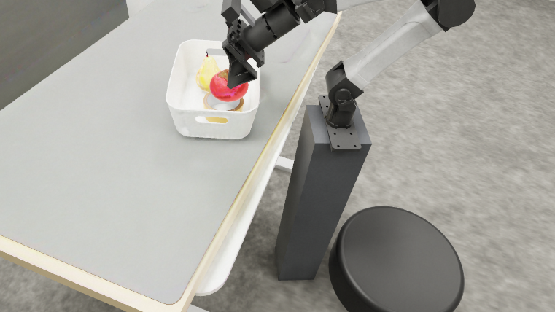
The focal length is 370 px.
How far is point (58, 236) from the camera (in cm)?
67.6
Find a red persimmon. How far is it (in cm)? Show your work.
Pixel: (232, 95)
Edges: (212, 77), (242, 97)
Size in pixels = sqrt((242 - 212)^2 + (97 - 77)^2) = 36 px
True size ≈ 8.0 cm
Distance = focal length * true size / size in pixels = 370 * 8.0 / 36 = 82.2 cm
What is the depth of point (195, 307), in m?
1.324
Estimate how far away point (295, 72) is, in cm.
107.8
